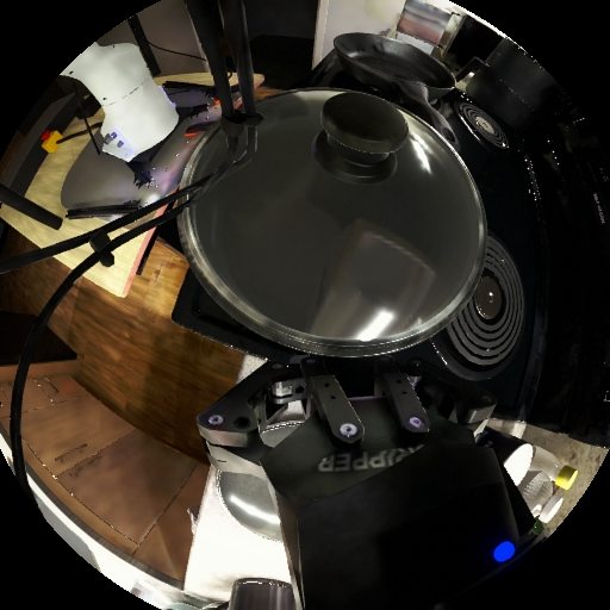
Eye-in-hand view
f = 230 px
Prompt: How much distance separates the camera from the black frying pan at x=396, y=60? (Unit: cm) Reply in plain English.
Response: Estimated at 30.0 cm.

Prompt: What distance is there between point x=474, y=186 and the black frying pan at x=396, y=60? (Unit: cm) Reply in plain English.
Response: Estimated: 54.4 cm.

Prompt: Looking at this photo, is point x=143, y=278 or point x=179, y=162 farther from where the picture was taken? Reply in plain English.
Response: Probably point x=143, y=278.

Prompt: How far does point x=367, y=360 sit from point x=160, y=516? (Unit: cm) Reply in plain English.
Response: 101.9 cm

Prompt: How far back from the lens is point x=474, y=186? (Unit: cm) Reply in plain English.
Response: The depth is 11.9 cm.

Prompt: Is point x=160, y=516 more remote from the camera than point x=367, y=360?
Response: yep

